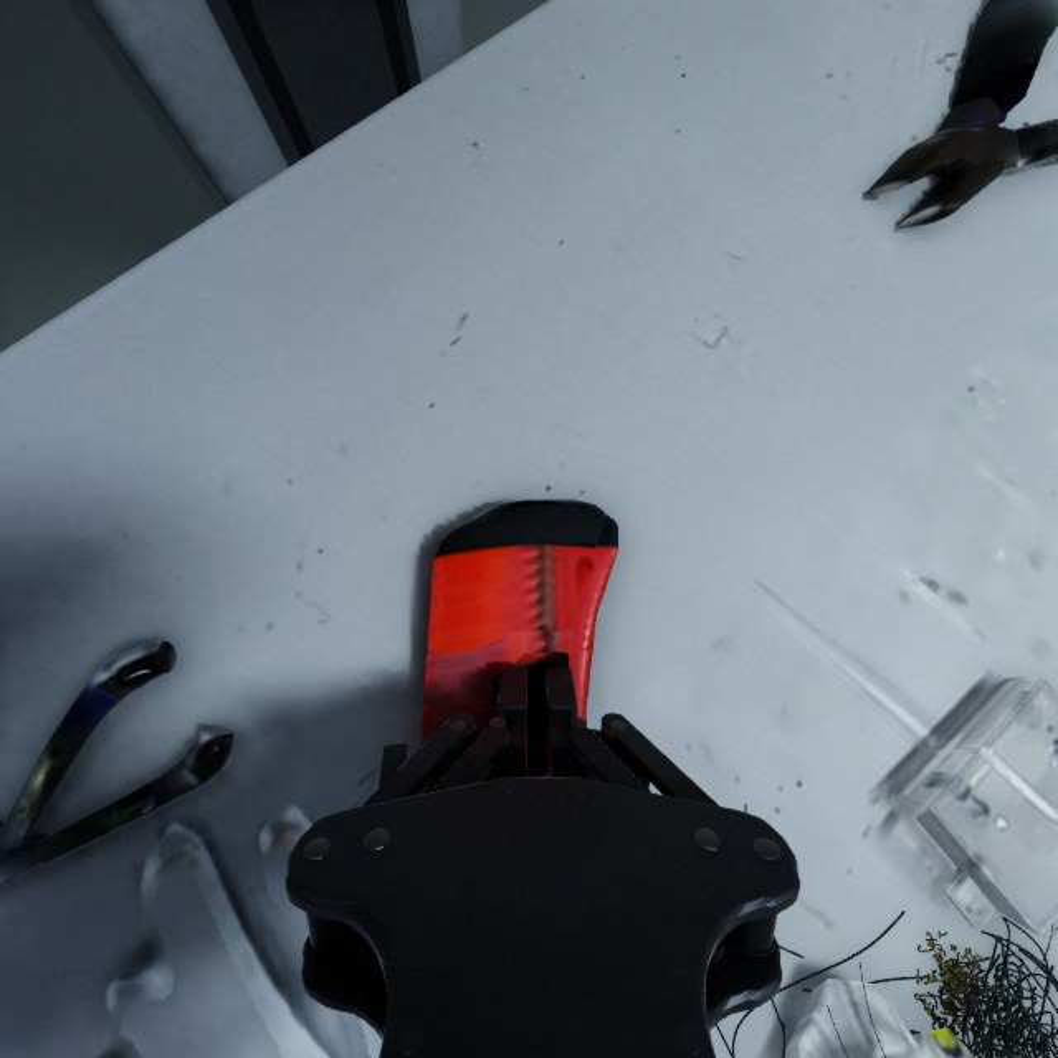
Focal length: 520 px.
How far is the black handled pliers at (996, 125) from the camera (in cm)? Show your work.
Real span ~ 5.0 cm
Edges: (953, 98), (1050, 160)
Apparent span = sqrt((1050 - 953)**2 + (160 - 98)**2) = 115 px
Distance = focal length * real span / apparent span = 520 * 5.0 / 115 = 22.6 cm
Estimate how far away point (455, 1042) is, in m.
0.066
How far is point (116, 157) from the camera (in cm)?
109.7
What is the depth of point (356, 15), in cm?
28.6
